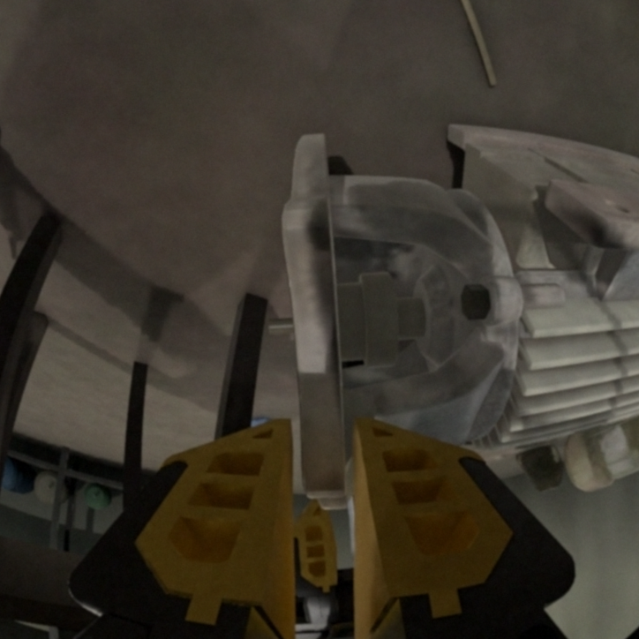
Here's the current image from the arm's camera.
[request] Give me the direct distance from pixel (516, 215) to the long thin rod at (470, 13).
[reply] about 12.2 cm
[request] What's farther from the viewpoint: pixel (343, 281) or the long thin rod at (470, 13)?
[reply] pixel (343, 281)
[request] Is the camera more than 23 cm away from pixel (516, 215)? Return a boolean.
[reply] false
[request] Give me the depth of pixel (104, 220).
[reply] about 24.8 cm
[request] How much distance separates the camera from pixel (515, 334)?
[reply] about 11.8 cm
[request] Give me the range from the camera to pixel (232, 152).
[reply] about 20.8 cm
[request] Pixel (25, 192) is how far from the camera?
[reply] about 20.8 cm
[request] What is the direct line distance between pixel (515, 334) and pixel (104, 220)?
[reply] about 30.8 cm
